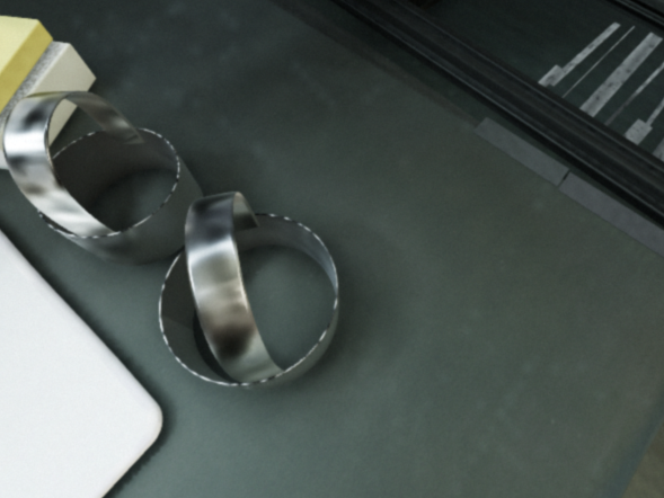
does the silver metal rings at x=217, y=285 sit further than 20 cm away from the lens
No.
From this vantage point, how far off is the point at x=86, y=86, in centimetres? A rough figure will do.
Around 22 cm.
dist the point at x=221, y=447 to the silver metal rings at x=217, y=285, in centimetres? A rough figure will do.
Around 9 cm.
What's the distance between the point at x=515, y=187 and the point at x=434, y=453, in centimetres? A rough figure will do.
Around 14 cm.
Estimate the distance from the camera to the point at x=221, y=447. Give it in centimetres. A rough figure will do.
Around 16 cm.
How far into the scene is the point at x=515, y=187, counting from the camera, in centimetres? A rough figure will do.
Around 19 cm.
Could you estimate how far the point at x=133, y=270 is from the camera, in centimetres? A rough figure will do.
Around 18 cm.
